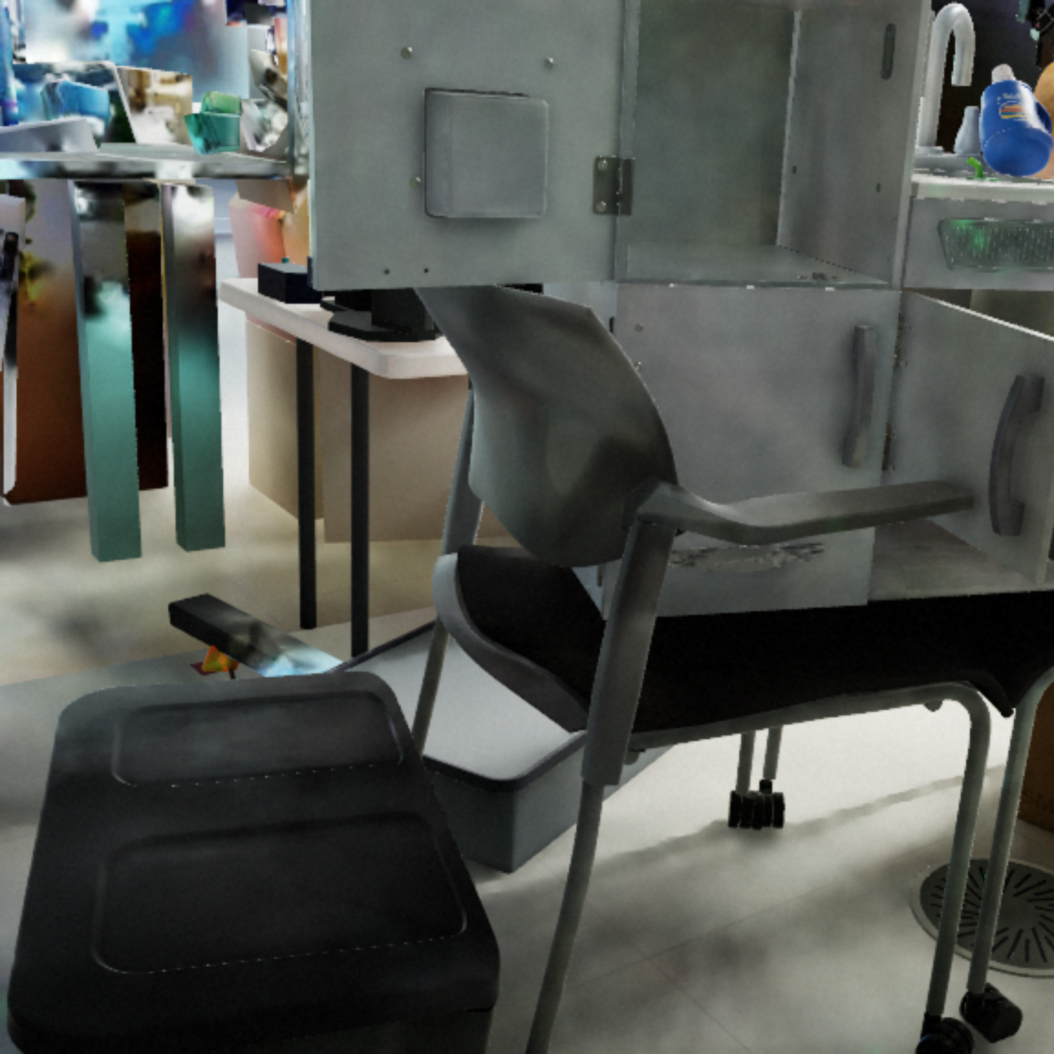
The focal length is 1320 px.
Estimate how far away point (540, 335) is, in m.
1.016
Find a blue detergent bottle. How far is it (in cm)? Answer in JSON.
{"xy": [1014, 139], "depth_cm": 129.5}
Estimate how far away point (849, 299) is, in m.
1.131
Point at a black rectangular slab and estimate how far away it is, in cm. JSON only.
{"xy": [183, 800], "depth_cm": 120.2}
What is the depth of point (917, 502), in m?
1.045
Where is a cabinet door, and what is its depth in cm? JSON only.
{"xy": [963, 419], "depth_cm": 107.6}
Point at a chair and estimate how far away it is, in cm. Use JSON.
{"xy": [597, 489], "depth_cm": 107.0}
